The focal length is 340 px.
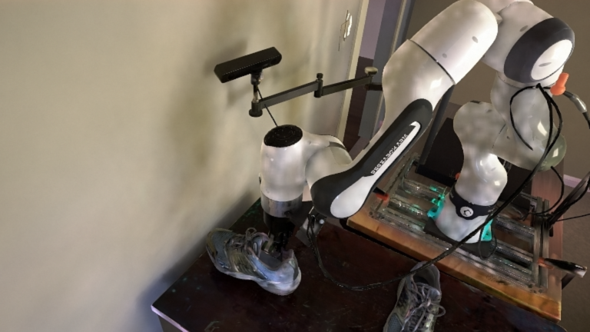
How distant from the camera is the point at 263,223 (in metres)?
1.033

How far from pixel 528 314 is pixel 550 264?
180 mm

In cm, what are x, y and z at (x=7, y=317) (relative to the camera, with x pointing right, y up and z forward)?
(-47.1, -24.7, 54.9)

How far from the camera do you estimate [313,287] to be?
869 mm

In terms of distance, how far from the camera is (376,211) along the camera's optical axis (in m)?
1.095

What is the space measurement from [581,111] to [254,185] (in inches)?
35.78

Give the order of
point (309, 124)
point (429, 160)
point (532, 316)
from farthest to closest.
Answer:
point (309, 124) → point (429, 160) → point (532, 316)

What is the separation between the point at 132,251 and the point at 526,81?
2.772ft

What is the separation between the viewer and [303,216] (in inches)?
27.01

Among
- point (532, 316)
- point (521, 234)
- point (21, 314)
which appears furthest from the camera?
point (521, 234)

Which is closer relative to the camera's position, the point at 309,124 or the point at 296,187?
the point at 296,187

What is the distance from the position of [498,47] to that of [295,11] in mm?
663

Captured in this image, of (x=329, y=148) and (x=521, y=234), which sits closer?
(x=329, y=148)

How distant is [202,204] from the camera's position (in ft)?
3.108

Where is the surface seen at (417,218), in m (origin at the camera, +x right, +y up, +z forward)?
(0.402, -0.173, 1.101)

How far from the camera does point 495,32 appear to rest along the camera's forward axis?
52.5 centimetres

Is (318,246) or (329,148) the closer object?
(329,148)

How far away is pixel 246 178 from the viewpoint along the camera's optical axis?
1129mm

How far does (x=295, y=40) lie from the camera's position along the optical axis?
111.1cm

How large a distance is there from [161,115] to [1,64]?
289mm

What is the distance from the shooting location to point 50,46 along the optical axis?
0.473 m

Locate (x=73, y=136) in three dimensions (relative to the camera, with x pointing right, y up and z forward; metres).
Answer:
(-0.361, 0.048, 0.547)

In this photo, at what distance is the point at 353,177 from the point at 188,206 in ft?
1.684
